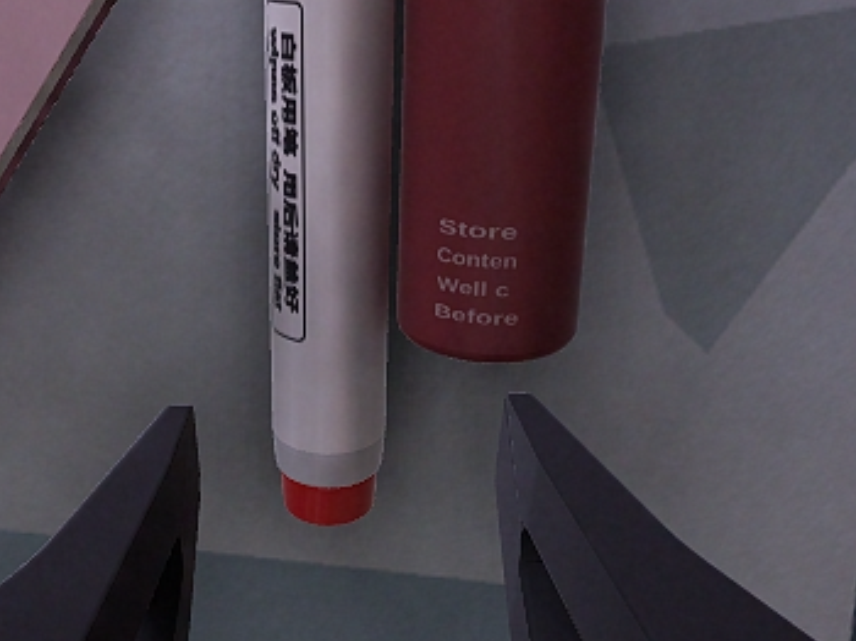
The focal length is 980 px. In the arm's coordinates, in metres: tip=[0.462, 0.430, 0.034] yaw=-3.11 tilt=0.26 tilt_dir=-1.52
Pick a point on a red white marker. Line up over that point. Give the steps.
Red white marker: at (331, 214)
Spot straight below the gripper: (345, 403)
Offset right in the picture ≈ -0.002 m
Offset up in the picture ≈ 0.025 m
Picture right, in the arm's axes = (cos(yaw), sin(yaw)) = (cos(-3.11), sin(-3.11)) = (-1.000, -0.032)
Picture up, in the arm's axes = (-sin(yaw), cos(yaw)) = (0.032, -1.000)
Move = offset right * picture right + offset up * picture up = -0.002 * (-1.000, -0.032) + 0.025 * (0.032, -1.000) = (0.003, -0.025) m
Goal = tip + move = (0.462, 0.430) + (0.003, -0.025) = (0.465, 0.405) m
Length of the move = sqrt(0.003^2 + (-0.025)^2) = 0.025 m
Lined up already (within 0.02 m)? 0.025 >= 0.02, so no
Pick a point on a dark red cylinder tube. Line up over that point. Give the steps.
Dark red cylinder tube: at (509, 160)
Spot straight below the gripper: (345, 403)
Offset right in the picture ≈ 0.017 m
Offset up in the picture ≈ 0.033 m
Picture right, in the arm's axes = (cos(yaw), sin(yaw)) = (cos(-3.11), sin(-3.11)) = (-1.000, -0.032)
Picture up, in the arm's axes = (-sin(yaw), cos(yaw)) = (0.032, -1.000)
Move = offset right * picture right + offset up * picture up = 0.017 * (-1.000, -0.032) + 0.033 * (0.032, -1.000) = (-0.016, -0.034) m
Goal = tip + move = (0.462, 0.430) + (-0.016, -0.034) = (0.446, 0.396) m
Length of the move = sqrt((-0.016)^2 + (-0.034)^2) = 0.038 m
Lined up already (within 0.02 m)? 0.038 >= 0.02, so no
